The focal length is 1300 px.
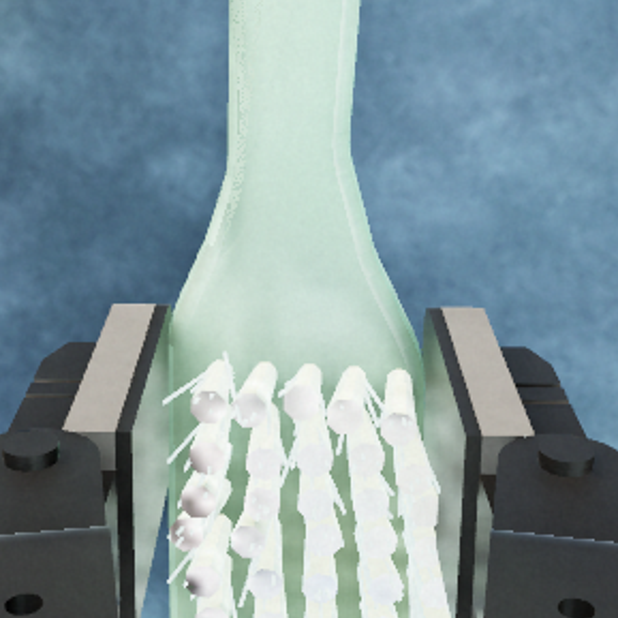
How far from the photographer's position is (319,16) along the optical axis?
14.1cm

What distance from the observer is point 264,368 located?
15.2 centimetres

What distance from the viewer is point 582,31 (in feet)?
0.597

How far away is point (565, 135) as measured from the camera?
0.616 ft

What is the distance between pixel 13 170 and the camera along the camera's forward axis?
7.49 inches

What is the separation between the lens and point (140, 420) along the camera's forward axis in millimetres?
130

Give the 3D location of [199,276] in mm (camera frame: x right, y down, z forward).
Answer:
(-13, -4, 152)

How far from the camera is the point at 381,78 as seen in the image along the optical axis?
185 mm

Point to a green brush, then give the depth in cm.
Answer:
[315,480], 14.8 cm

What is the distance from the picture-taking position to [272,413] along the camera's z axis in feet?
0.502

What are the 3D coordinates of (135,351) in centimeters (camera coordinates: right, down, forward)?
(-1.9, 0.5, 14.2)
